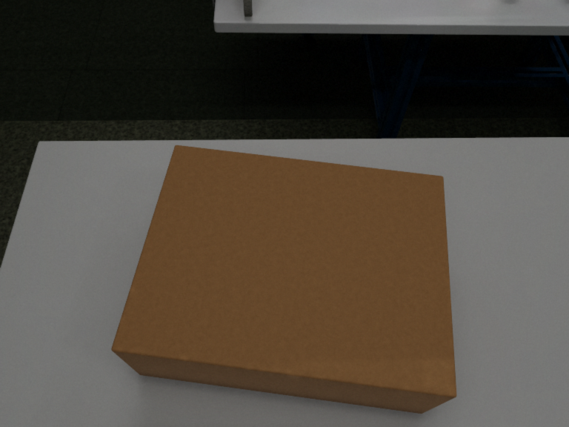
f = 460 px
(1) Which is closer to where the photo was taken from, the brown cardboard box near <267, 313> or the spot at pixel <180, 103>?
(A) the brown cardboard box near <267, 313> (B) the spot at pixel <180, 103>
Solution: (A) the brown cardboard box near <267, 313>
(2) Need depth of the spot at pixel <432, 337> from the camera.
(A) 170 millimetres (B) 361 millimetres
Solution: (B) 361 millimetres
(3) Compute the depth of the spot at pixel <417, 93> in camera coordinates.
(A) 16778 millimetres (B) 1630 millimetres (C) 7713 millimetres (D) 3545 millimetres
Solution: (B) 1630 millimetres
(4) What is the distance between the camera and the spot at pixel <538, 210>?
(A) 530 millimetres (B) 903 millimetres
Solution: (A) 530 millimetres
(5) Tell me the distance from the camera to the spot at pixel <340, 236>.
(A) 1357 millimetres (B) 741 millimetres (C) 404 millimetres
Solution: (C) 404 millimetres
